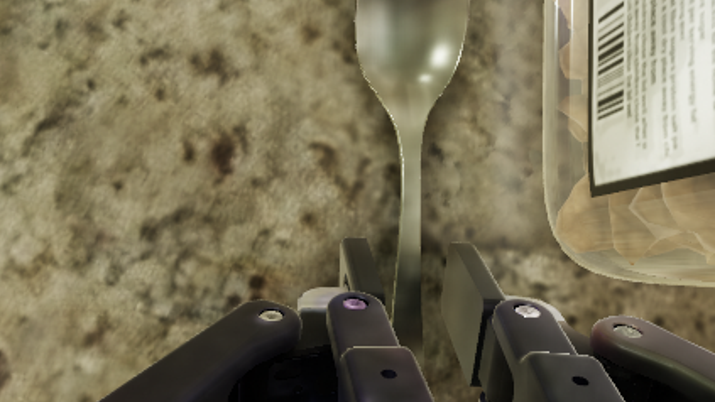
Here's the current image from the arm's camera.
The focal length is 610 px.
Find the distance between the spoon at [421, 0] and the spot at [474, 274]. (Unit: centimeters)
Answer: 8.5 cm.
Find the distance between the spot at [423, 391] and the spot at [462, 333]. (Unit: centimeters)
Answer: 6.2 cm.
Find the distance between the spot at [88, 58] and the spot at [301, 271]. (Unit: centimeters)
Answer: 8.9 cm.
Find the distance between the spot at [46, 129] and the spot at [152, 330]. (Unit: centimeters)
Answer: 6.6 cm.
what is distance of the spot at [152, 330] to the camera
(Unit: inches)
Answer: 6.6 in.
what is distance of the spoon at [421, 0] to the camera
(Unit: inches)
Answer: 7.3 in.
